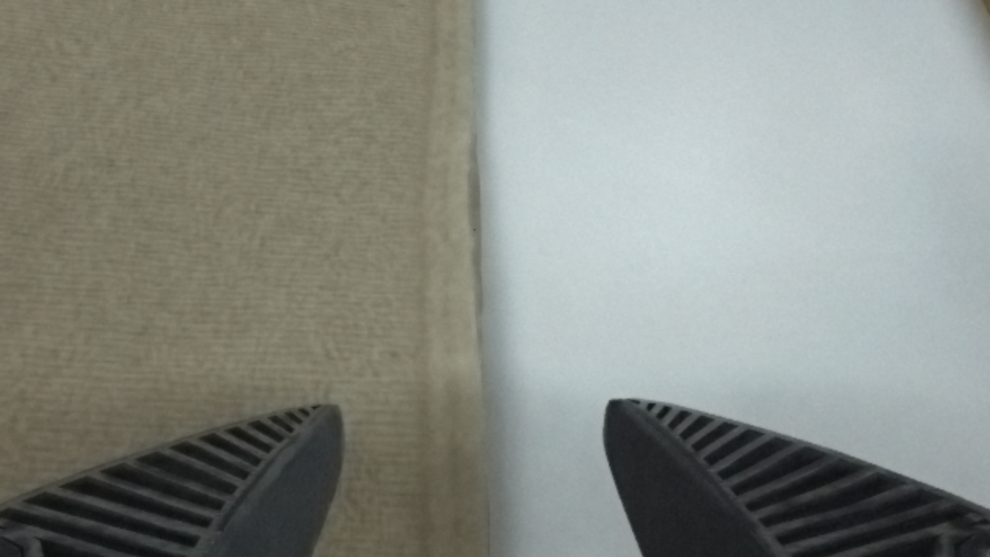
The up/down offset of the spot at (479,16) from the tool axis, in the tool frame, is 0.074 m up.
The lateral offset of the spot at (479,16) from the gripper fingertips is 0.004 m right.
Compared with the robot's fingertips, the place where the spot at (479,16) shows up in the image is higher.
